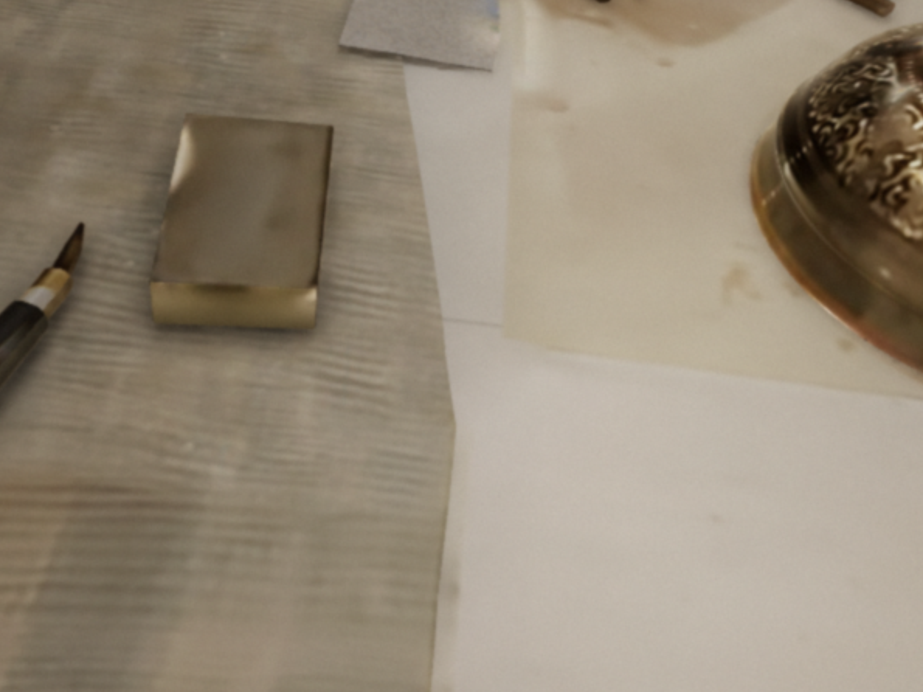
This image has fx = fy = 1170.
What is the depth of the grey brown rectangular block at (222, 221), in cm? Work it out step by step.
Real size ≈ 6.4 cm
Opposite edges: (162, 216), (323, 231)
Size in pixels = sqrt((323 - 162)^2 + (231 - 216)^2) = 162 px
Distance from the camera = focal length * real size / size in pixels = 1170 * 6.4 / 162 = 46.2 cm
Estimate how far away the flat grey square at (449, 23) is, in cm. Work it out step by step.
Real size ≈ 8.5 cm
Opposite edges: (353, 1), (501, 35)
Size in pixels = sqrt((501 - 353)^2 + (35 - 1)^2) = 152 px
Distance from the camera = focal length * real size / size in pixels = 1170 * 8.5 / 152 = 65.4 cm
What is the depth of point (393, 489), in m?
0.424
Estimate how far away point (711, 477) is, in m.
0.457
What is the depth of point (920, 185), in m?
0.515
